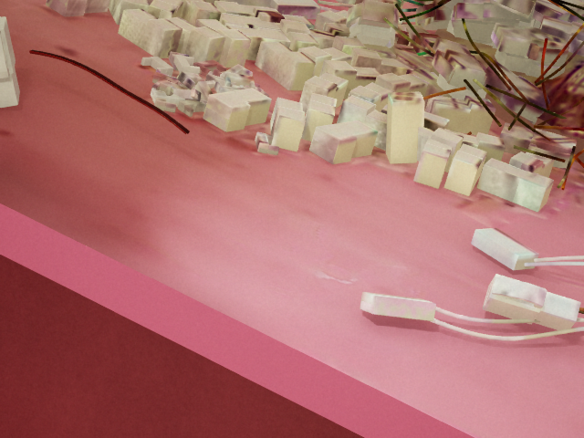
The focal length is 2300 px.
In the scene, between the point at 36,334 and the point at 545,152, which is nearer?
the point at 545,152

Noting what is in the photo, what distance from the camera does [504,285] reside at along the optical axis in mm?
718

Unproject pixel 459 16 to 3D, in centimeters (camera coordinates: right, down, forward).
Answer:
(6.6, -8.0, 91.1)

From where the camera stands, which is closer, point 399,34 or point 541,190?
point 541,190

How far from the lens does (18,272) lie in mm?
1307

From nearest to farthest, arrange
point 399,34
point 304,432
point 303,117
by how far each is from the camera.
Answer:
point 303,117 → point 399,34 → point 304,432

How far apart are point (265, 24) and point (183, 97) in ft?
0.308

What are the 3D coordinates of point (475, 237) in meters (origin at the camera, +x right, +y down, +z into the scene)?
(0.062, 0.006, 0.782)

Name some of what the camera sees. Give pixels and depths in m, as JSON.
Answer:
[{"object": "off-white rectangular block", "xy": [522, 190], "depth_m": 0.831}]

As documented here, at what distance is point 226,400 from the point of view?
1261mm

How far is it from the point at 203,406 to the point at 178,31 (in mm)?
433

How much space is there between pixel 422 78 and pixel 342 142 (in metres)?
0.096

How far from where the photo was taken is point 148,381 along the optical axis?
128.3cm

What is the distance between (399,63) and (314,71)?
42mm

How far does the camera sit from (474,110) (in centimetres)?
88.4

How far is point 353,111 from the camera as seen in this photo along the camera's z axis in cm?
84.8

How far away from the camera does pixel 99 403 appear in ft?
4.271

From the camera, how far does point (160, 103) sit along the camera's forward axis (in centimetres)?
82.3
